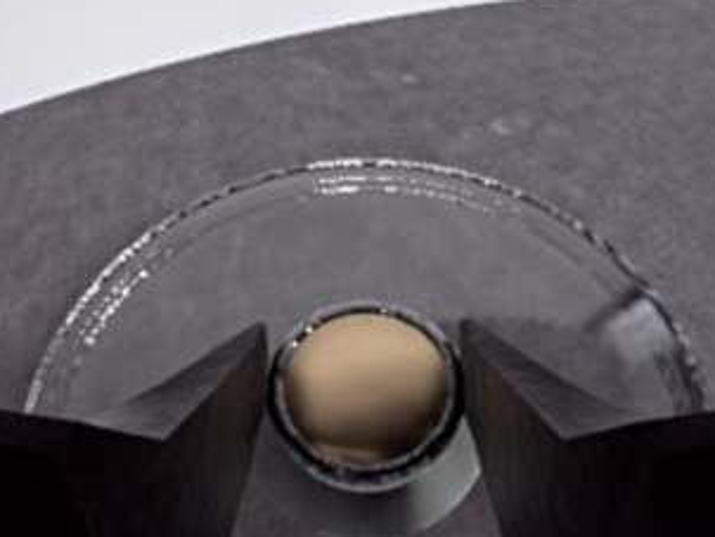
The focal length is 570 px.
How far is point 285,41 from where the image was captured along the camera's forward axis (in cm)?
39.5

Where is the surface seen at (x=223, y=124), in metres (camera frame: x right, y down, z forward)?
(-0.083, -0.088, 0.339)

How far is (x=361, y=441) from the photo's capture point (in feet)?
0.39

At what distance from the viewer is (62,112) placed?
35.4 centimetres

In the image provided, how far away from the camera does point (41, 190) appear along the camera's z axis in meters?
0.31

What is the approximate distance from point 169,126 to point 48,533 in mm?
315

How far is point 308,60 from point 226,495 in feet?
1.10

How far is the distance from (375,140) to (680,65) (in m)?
0.26

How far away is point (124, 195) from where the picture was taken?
1.001 ft

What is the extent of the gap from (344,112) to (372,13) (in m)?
0.13

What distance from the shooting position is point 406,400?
12.3cm

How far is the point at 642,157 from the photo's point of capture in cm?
31.7

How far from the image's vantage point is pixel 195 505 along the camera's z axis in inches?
3.52

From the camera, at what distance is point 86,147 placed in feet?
1.08

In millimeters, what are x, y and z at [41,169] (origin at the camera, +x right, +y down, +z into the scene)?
(-200, -59, 321)

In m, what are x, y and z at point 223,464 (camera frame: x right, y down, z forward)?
(-0.025, 0.037, 0.102)

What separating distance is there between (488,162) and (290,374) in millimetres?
224
